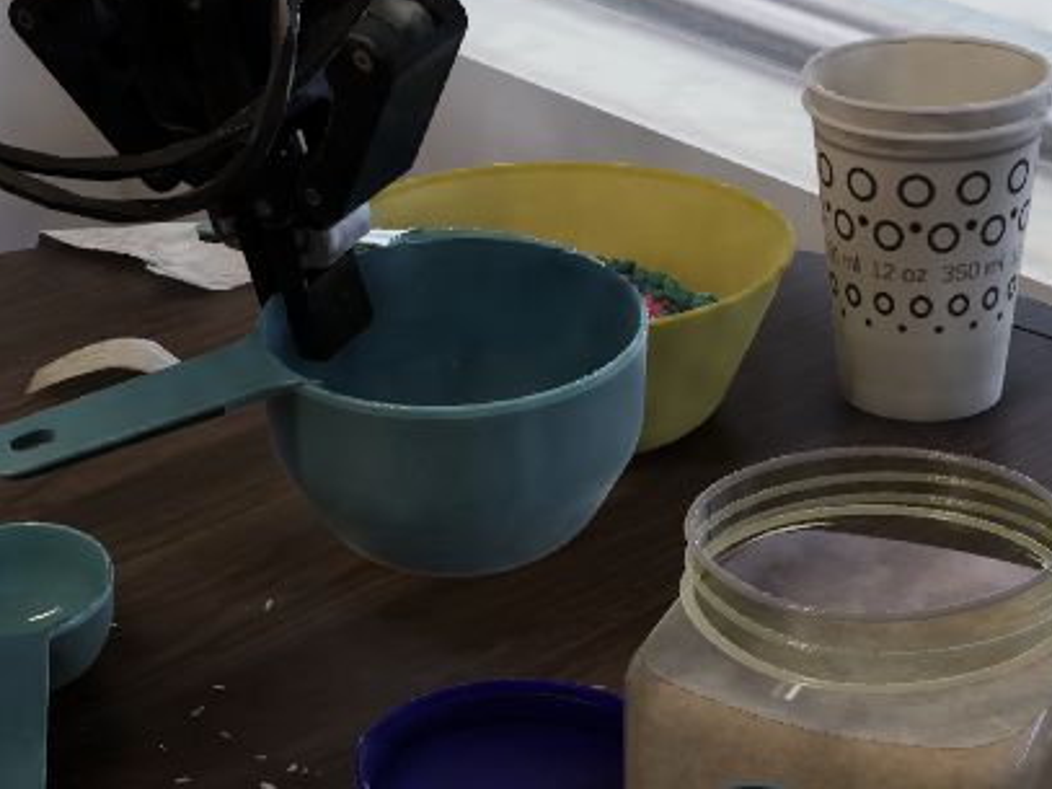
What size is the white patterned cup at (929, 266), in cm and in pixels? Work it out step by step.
True span ≈ 14.4 cm
Endpoints: (929, 33), (929, 421)
Apparent span = 421 − 33 = 388 px
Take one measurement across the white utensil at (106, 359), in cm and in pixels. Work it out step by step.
True span ≈ 5.0 cm
Endpoints: (36, 373), (164, 349)
Apparent span = √((164 − 36)² + (373 − 349)²) = 130 px
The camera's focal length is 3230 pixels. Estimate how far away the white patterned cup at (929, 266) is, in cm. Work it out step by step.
Depth = focal length × true span ÷ apparent span = 3230 × 14.4 ÷ 388 = 119.9 cm
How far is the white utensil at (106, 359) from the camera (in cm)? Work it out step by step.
Depth = focal length × true span ÷ apparent span = 3230 × 5.0 ÷ 130 = 124.2 cm
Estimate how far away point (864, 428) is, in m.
1.167
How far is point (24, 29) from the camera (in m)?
0.772
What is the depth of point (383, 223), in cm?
122.8
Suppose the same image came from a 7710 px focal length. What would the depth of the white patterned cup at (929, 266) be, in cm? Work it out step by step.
Depth = focal length × true span ÷ apparent span = 7710 × 14.4 ÷ 388 = 286.1 cm
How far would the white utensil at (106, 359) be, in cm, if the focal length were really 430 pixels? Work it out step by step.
Depth = focal length × true span ÷ apparent span = 430 × 5.0 ÷ 130 = 16.5 cm
